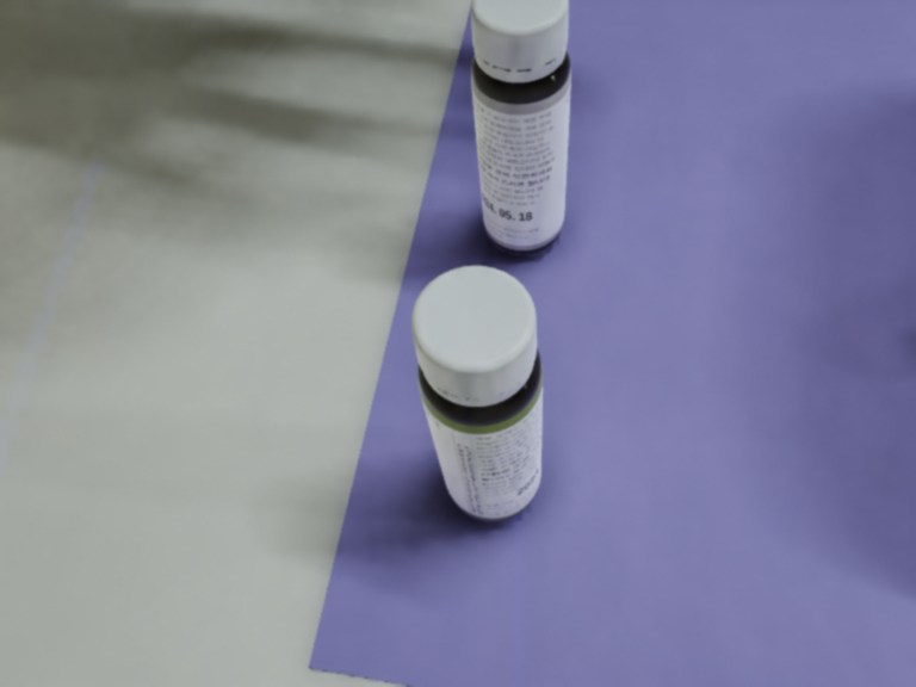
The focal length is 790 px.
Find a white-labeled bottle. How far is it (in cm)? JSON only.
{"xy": [528, 122], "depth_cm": 18.4}
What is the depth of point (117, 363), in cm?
22.8
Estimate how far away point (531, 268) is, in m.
0.231
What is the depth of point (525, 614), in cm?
18.3
